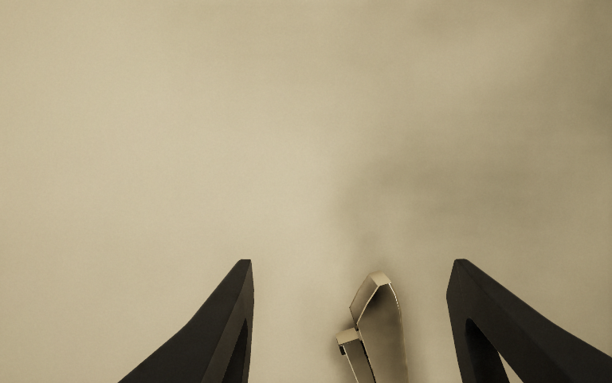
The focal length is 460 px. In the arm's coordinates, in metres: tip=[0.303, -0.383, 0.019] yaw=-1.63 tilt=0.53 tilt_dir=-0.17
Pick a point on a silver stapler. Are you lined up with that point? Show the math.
Silver stapler: at (390, 357)
Where the gripper would land: (329, 240)
Error right in the picture: about 0.019 m
Error up in the picture: about -0.039 m
Picture right, in the arm's axes = (cos(yaw), sin(yaw)) = (cos(-1.63), sin(-1.63)) = (-0.059, -0.998)
Picture up, in the arm's axes = (-sin(yaw), cos(yaw)) = (0.998, -0.059)
Move = error right * picture right + error up * picture up = 0.019 * (-0.059, -0.998) + (-0.039) * (0.998, -0.059) = (-0.040, -0.017) m
Goal = tip + move = (0.303, -0.383) + (-0.040, -0.017) = (0.263, -0.400) m
Length of the move = sqrt((-0.040)^2 + (-0.017)^2) = 0.043 m
Lined up (within 0.02 m)? 0.043 >= 0.02, so no
